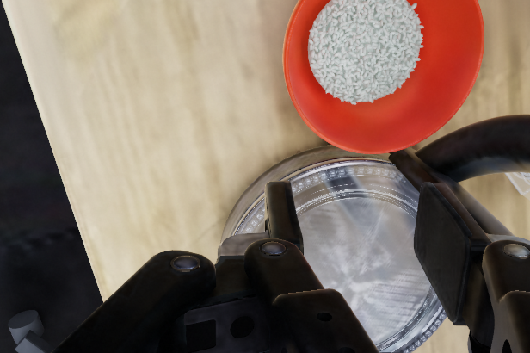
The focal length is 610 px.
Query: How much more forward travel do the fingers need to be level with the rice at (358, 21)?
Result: 0.192 m
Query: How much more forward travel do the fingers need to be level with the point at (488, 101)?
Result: 0.226 m
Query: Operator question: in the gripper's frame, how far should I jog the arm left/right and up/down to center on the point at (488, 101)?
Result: right: 0.128 m, then down: 0.030 m
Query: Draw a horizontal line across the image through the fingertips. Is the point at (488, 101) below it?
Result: no
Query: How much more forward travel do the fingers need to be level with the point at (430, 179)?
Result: 0.142 m
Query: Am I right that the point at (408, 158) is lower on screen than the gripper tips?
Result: no
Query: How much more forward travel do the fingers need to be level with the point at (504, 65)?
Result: 0.227 m
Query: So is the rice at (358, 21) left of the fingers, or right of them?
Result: right
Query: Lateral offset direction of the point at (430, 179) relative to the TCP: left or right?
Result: right
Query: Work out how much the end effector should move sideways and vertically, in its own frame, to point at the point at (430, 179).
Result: right: 0.069 m, then down: 0.049 m
